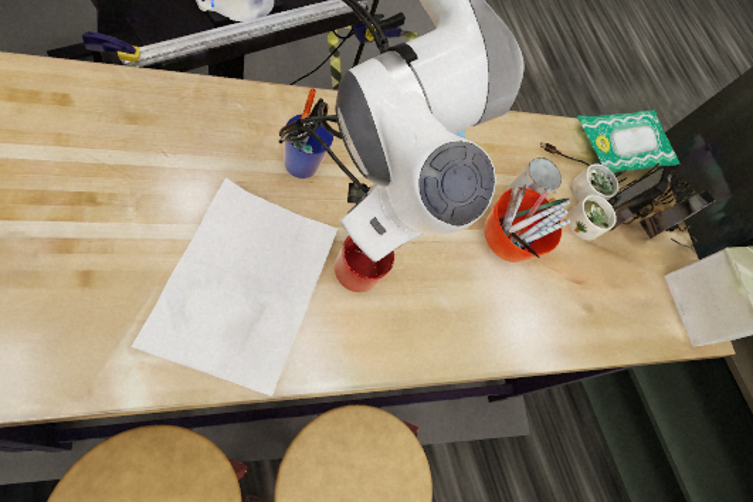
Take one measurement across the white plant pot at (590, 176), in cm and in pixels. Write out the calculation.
Actual size ≈ 9.7 cm
Edge pixels: (571, 185), (616, 180)
Apparent size = √((616 - 571)² + (185 - 180)²) = 45 px
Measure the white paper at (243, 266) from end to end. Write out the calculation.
Actual size ≈ 29.0 cm
Edge pixels: (202, 371), (269, 202)
Apparent size = √((269 - 202)² + (371 - 202)²) = 182 px
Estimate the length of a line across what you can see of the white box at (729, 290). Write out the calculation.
Actual size ≈ 16.9 cm
Edge pixels: (714, 253), (748, 335)
Apparent size = √((748 - 714)² + (335 - 253)²) = 89 px
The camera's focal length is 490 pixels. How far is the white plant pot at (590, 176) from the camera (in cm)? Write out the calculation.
Depth = focal length · actual size / apparent size = 490 · 9.7 / 45 = 105.6 cm
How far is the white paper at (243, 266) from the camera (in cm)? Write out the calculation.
Depth = focal length · actual size / apparent size = 490 · 29.0 / 182 = 78.1 cm
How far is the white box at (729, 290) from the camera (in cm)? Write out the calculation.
Depth = focal length · actual size / apparent size = 490 · 16.9 / 89 = 93.0 cm
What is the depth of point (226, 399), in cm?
70.2
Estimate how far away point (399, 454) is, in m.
1.06
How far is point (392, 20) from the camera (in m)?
1.29
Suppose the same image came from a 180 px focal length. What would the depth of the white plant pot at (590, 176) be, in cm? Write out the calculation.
Depth = focal length · actual size / apparent size = 180 · 9.7 / 45 = 38.8 cm
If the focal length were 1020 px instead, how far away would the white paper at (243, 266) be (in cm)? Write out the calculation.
Depth = focal length · actual size / apparent size = 1020 · 29.0 / 182 = 162.5 cm
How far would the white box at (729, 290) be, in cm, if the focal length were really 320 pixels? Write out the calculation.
Depth = focal length · actual size / apparent size = 320 · 16.9 / 89 = 60.8 cm
